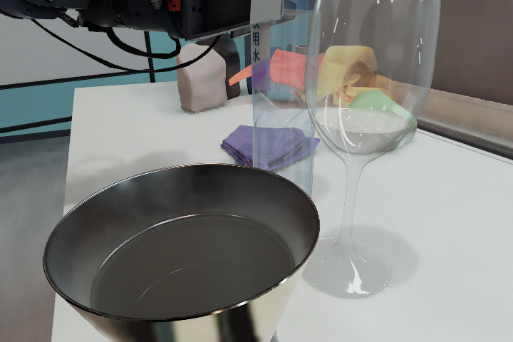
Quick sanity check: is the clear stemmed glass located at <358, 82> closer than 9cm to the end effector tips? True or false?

false

